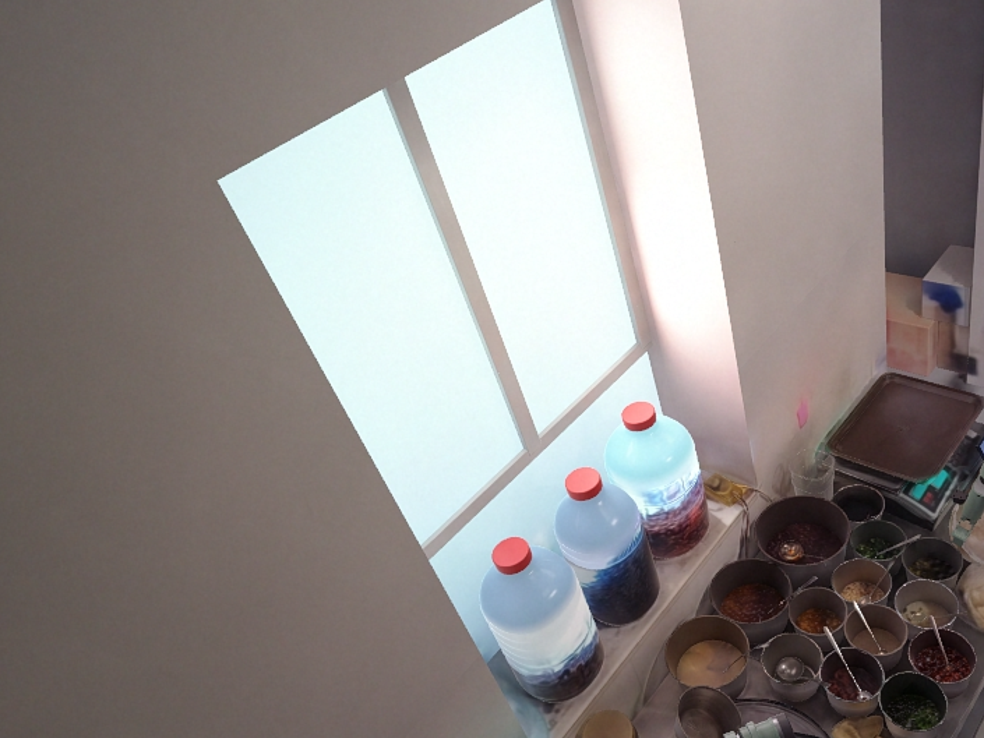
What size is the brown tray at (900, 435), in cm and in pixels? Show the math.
Actual size ~ 30.3 cm
Edge pixels: (854, 407), (959, 443)
Apparent size = sqrt((959 - 854)**2 + (443 - 407)**2) = 111 px
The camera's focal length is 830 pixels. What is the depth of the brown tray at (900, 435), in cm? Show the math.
Distance from the camera = focal length * actual size / apparent size = 830 * 30.3 / 111 = 226.6 cm
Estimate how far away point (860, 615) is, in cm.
190.0
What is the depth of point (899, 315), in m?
3.639
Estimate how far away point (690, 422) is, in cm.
210.9
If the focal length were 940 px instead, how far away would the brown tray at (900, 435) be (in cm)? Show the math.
Distance from the camera = focal length * actual size / apparent size = 940 * 30.3 / 111 = 256.6 cm
